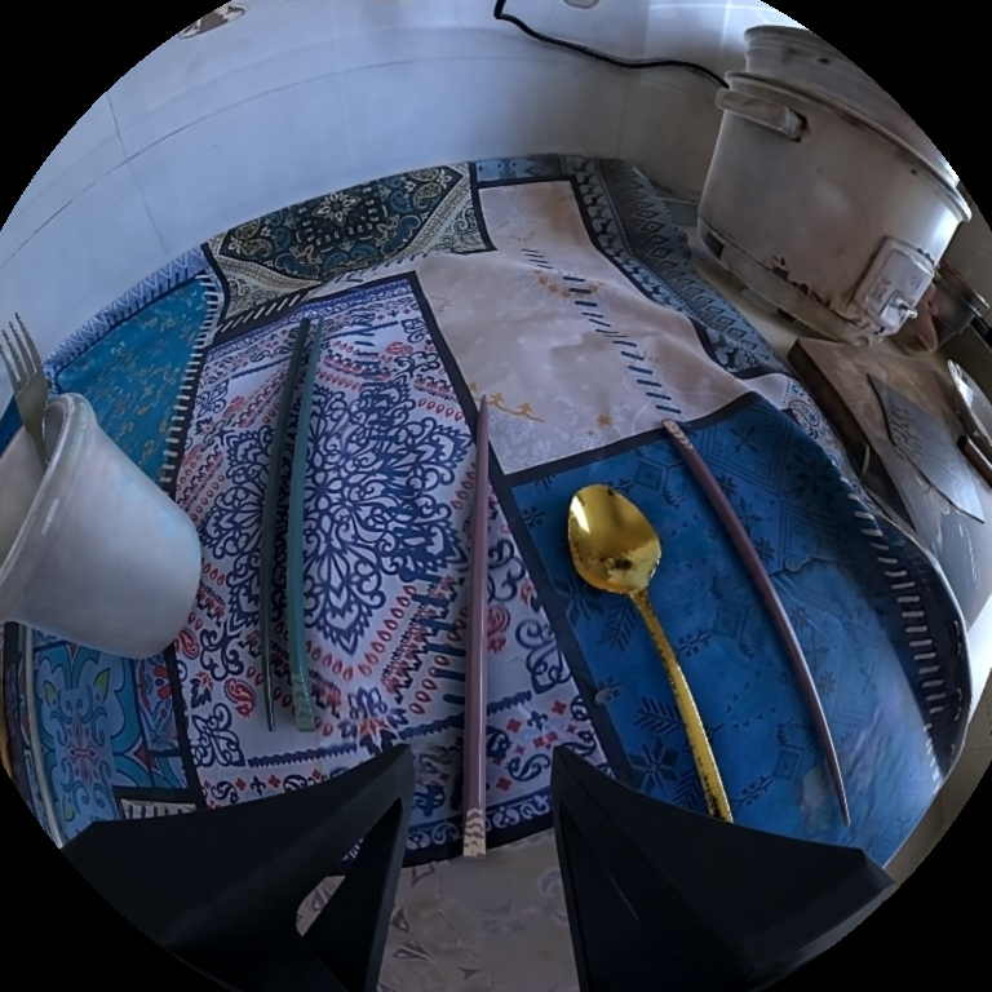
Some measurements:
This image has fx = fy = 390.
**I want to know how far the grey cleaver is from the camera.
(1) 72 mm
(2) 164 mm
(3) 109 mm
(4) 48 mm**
2

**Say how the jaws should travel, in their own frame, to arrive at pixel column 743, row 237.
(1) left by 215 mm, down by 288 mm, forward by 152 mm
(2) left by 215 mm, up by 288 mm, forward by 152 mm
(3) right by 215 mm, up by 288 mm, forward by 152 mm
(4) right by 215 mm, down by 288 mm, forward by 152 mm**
3

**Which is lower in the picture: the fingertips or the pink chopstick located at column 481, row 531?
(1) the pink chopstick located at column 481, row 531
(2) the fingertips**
2

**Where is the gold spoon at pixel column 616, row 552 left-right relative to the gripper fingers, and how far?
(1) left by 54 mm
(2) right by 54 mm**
2

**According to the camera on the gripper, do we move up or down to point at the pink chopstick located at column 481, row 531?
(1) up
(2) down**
1

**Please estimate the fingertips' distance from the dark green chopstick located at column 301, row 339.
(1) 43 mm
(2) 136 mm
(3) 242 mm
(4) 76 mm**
3

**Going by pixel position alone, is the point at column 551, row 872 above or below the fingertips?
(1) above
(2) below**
2

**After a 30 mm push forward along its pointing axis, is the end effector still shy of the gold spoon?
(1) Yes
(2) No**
1

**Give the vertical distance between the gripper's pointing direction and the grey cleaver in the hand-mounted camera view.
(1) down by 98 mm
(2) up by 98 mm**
2

